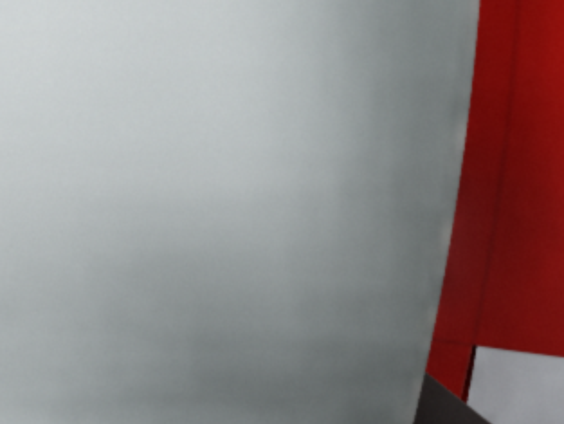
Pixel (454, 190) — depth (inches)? 1.3
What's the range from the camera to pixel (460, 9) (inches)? 1.1
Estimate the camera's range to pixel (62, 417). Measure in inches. 1.4
